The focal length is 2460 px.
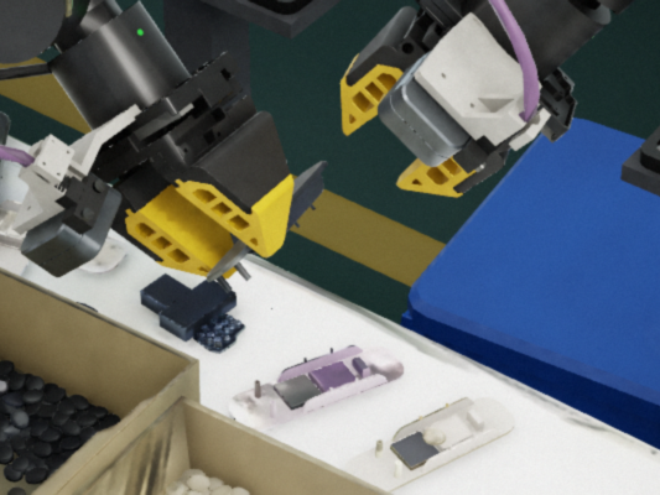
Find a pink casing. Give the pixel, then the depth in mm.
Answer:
(291, 399), 1342 mm

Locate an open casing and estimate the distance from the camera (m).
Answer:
[403, 458], 1.307 m

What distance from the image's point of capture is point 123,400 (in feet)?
4.348

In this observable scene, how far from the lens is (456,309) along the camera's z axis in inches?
75.58

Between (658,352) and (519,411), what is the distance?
0.558m

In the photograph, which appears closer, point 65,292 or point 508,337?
point 65,292

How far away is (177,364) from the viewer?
127.8cm

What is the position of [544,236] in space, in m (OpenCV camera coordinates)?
(0.173, -0.009, 1.987)

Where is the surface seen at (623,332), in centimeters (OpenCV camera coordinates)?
(22.7, 6.6, 190.0)

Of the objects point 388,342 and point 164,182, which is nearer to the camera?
point 164,182

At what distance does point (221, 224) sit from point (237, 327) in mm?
171

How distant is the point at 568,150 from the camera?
2.074 metres

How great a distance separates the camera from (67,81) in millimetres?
1227

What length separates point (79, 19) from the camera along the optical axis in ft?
3.893

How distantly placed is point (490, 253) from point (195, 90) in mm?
798

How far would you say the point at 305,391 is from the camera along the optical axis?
1.347 meters

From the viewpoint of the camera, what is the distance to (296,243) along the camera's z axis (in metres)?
2.681

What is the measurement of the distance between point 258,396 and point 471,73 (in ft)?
0.855

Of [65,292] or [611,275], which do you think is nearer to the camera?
[65,292]
